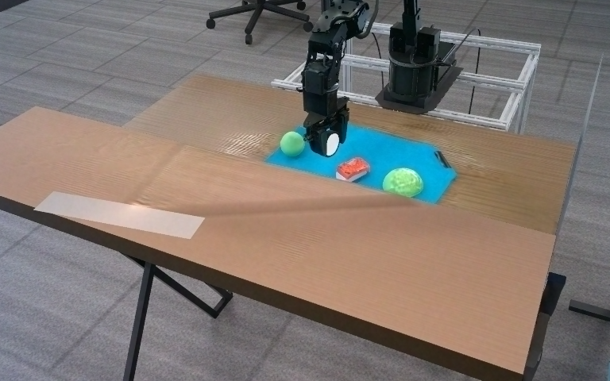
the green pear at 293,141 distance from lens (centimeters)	100.8
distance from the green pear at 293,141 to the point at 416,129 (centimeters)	24.3
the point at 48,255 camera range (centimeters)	194.6
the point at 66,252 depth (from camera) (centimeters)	195.8
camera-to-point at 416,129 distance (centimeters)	109.3
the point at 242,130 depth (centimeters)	112.0
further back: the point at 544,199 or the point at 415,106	point at 415,106
